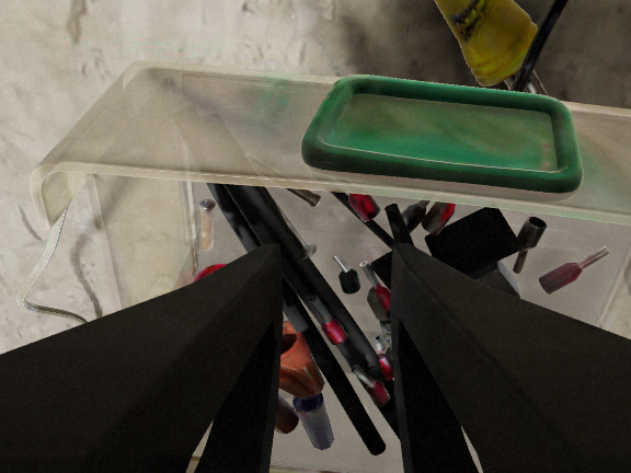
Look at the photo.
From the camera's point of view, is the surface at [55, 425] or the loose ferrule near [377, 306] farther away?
The loose ferrule near [377, 306].
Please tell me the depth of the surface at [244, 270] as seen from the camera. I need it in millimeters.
About 82mm.
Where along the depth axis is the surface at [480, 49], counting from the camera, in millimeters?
About 198mm.
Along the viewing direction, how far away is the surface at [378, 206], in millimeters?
About 133mm.
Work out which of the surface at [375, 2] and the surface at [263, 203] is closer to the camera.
The surface at [263, 203].
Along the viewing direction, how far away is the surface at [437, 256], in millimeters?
About 140mm.
